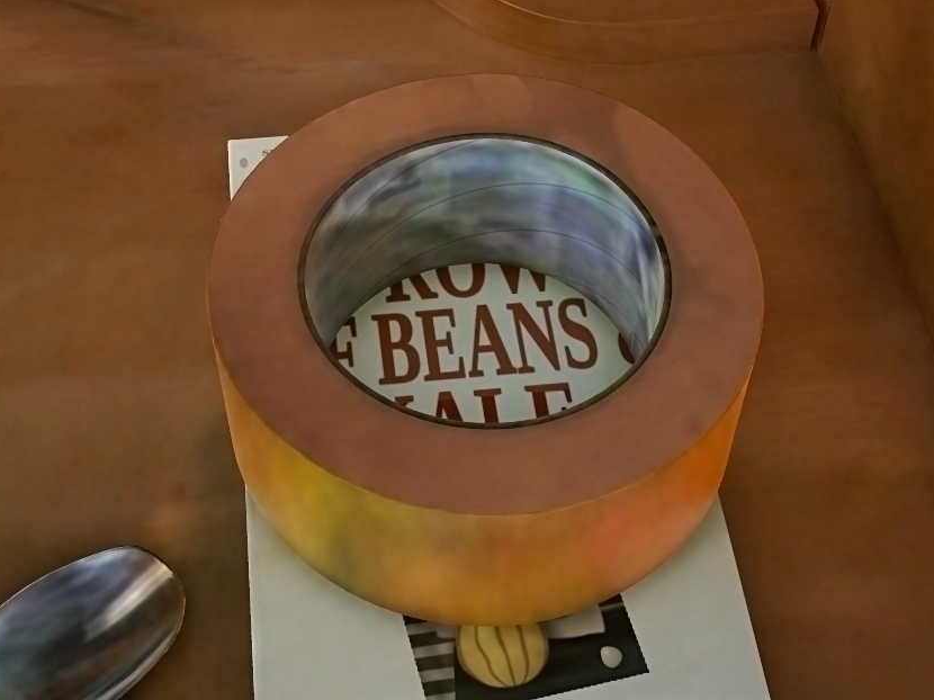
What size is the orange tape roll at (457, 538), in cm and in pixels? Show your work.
True size ≈ 12.6 cm
Opposite edges: (442, 76), (547, 619)
Apparent size = sqrt((547 - 442)^2 + (619 - 76)^2) = 553 px
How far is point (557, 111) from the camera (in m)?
0.356
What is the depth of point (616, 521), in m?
0.304
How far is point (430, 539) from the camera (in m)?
0.301
